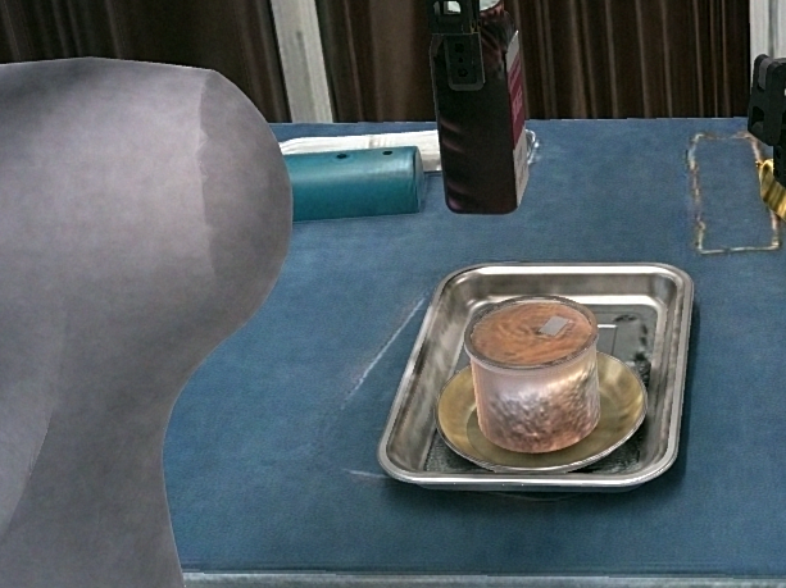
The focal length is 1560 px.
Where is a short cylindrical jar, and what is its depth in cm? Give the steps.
Position in the image: (540, 401)
Edge pixels: (477, 408), (599, 396)
Span in pixels = sqrt((599 - 477)^2 + (408 - 396)^2) = 123 px
Actual span: about 7.7 cm
Depth = focal length * actual span / span in pixels = 1560 * 7.7 / 123 = 97.7 cm
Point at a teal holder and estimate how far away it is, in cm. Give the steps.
Position in the image: (360, 192)
Edge pixels: (352, 149), (356, 217)
Span in pixels = sqrt((356 - 352)^2 + (217 - 149)^2) = 68 px
Actual span: about 5.6 cm
Depth = focal length * actual span / span in pixels = 1560 * 5.6 / 68 = 128.5 cm
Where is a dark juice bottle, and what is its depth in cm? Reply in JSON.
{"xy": [471, 181], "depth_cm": 99.9}
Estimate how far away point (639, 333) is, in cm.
107.6
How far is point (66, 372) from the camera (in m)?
0.53
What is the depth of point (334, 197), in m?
1.24
